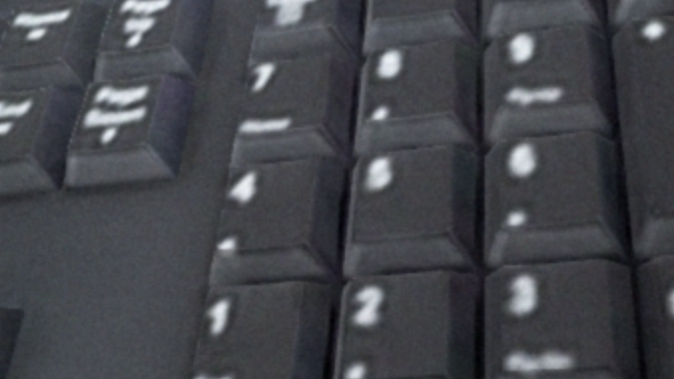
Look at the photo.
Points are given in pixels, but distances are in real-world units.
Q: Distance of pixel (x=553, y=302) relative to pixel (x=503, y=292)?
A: about 6mm
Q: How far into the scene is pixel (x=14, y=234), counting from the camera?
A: about 143mm
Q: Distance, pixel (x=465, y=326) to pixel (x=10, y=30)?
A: about 97mm
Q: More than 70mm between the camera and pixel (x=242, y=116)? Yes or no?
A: yes
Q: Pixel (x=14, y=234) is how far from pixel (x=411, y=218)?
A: about 63mm
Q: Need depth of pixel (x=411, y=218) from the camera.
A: about 117mm
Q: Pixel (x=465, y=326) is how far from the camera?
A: about 110mm
